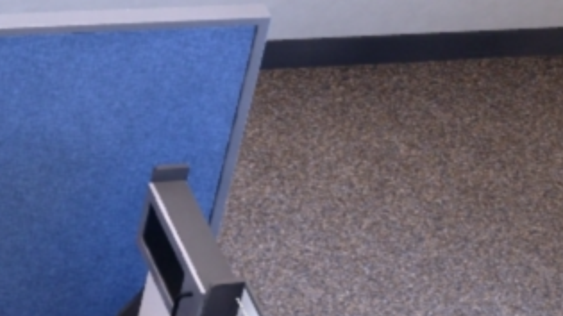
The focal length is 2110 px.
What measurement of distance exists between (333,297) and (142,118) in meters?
1.558

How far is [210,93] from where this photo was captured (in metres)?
4.098

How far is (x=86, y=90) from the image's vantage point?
3.981 m

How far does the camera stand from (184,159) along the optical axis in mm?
4185

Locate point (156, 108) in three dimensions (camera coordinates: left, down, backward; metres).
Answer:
(0.242, -0.097, -4.072)

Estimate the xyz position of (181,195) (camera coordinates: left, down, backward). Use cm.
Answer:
(19.3, 7.2, -405.2)

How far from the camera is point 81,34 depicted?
3892 millimetres

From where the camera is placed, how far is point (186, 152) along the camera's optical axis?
417.5 centimetres

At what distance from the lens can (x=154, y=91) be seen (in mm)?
4044

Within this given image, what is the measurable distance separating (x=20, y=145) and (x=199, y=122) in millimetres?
363

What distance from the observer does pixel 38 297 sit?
4283 millimetres

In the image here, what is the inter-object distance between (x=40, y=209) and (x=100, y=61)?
364 millimetres

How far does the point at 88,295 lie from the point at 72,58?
2.053ft

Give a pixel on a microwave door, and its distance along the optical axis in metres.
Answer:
[179,277], 3.946 metres

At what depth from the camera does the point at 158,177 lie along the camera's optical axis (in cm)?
406.3
